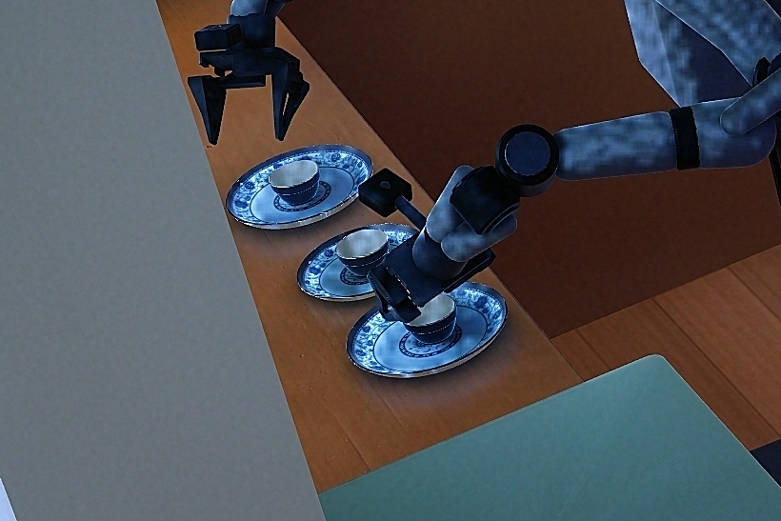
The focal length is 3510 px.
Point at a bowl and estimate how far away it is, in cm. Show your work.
Location: (298, 173)
Edges: (272, 189), (319, 177)
Apparent span = √((319 - 272)² + (189 - 177)²) = 49 px
True span ≈ 5.7 cm
Depth = focal length · true span / apparent span = 3510 · 5.7 / 49 = 408.3 cm
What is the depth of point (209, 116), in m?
4.044
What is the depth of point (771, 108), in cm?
352.2
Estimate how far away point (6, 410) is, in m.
2.219
